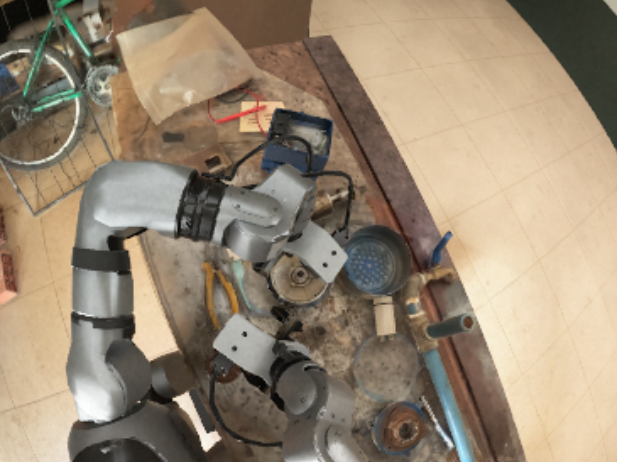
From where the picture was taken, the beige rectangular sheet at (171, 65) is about 60.3 centimetres away.
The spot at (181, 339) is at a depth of 50.9 centimetres.
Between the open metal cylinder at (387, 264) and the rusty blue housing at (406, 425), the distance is 29.6 centimetres.
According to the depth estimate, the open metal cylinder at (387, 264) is 62.1 centimetres from the camera.
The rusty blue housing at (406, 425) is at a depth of 51.5 centimetres.
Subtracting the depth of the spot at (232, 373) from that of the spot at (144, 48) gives 11.7 centimetres.
